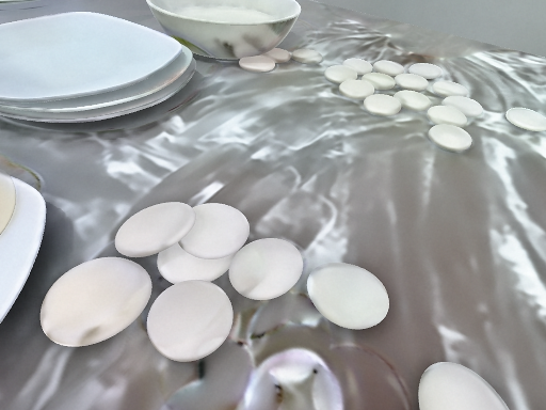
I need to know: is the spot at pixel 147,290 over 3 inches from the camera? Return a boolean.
True
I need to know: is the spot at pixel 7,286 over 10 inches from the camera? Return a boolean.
False
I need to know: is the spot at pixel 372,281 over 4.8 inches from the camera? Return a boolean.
True
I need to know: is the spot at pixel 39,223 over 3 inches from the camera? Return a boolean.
True
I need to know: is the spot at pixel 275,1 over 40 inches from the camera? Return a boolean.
False
